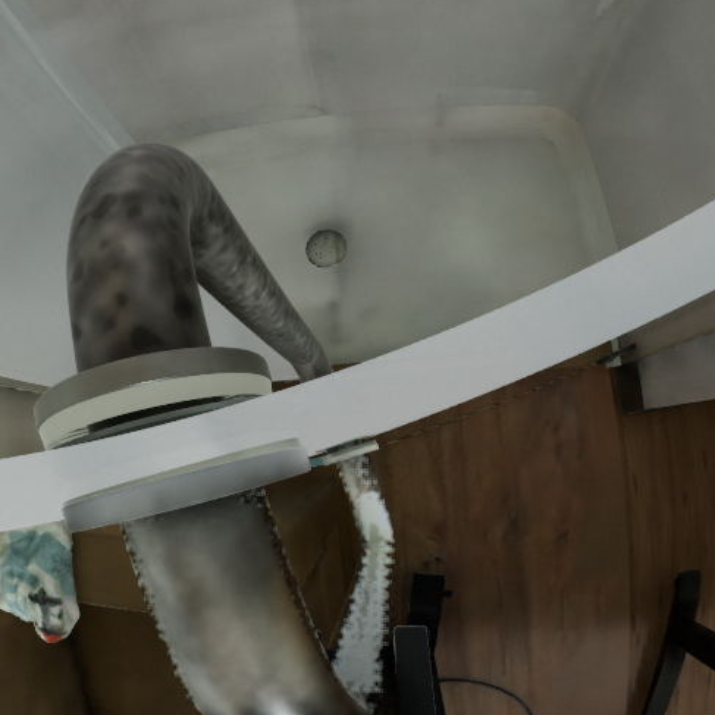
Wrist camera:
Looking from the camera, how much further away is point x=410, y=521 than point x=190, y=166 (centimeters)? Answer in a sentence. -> The distance from the camera to point x=410, y=521 minus the distance to point x=190, y=166 comes out to 107.8 centimetres.
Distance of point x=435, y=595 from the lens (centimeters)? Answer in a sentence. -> The camera sees point x=435, y=595 at a depth of 103.2 centimetres.
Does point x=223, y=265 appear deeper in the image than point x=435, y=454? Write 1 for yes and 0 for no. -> 0
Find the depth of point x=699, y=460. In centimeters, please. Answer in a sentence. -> The camera is separated from point x=699, y=460 by 111.4 centimetres.
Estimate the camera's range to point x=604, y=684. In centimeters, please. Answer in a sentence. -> Looking through the camera, point x=604, y=684 is about 103.0 centimetres away.
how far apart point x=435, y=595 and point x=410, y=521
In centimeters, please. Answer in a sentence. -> The 3D distance between point x=435, y=595 and point x=410, y=521 comes to 20.1 centimetres.
